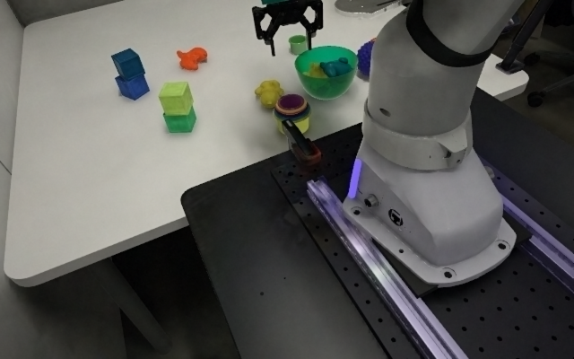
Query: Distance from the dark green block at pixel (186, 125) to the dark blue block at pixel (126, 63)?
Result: approximately 247mm
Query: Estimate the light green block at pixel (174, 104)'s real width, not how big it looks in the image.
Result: approximately 76mm
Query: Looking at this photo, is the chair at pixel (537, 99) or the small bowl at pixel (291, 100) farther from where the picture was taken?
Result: the chair
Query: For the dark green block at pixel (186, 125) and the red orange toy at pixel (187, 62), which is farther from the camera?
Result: the red orange toy
